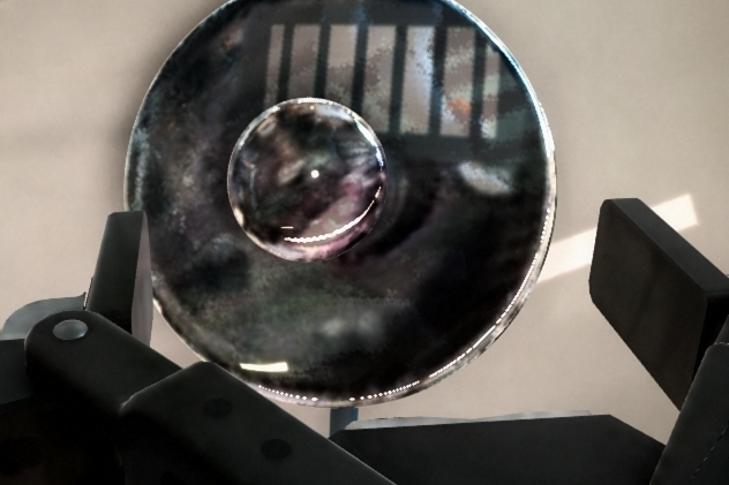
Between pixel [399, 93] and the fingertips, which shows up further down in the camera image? the fingertips
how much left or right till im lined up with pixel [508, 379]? right: 7 cm
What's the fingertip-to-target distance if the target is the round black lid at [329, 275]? around 7 cm
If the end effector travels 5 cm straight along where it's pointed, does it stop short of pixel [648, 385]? yes
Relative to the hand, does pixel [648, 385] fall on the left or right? right
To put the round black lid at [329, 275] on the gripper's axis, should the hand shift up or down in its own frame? down
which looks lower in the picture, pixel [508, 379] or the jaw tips pixel [508, 379]
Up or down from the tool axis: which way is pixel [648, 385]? down
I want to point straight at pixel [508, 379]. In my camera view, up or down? down
